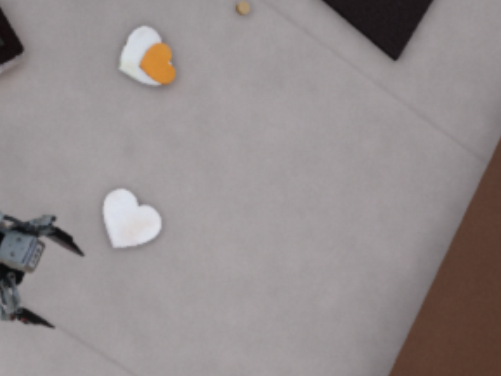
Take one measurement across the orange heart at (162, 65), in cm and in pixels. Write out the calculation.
True span ~ 5.7 cm
Edge pixels: (147, 50), (174, 77)
Span in the image = sqrt((174 - 147)**2 + (77 - 50)**2) = 38 px
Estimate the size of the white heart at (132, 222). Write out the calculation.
True span ~ 8.2 cm
Edge pixels: (122, 189), (140, 244)
Span in the image = sqrt((140 - 122)**2 + (244 - 189)**2) = 58 px
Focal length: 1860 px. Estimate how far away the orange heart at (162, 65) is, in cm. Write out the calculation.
Distance = focal length * true span / span in the image = 1860 * 5.7 / 38 = 279.0 cm
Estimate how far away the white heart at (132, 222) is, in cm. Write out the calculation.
Distance = focal length * true span / span in the image = 1860 * 8.2 / 58 = 263.0 cm
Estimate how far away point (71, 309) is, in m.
2.580
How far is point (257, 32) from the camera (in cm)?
278.4
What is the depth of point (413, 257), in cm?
283.4
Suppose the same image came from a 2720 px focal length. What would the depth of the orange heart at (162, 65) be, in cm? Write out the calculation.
Distance = focal length * true span / span in the image = 2720 * 5.7 / 38 = 408.0 cm
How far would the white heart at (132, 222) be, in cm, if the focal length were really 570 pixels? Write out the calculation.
Distance = focal length * true span / span in the image = 570 * 8.2 / 58 = 80.6 cm
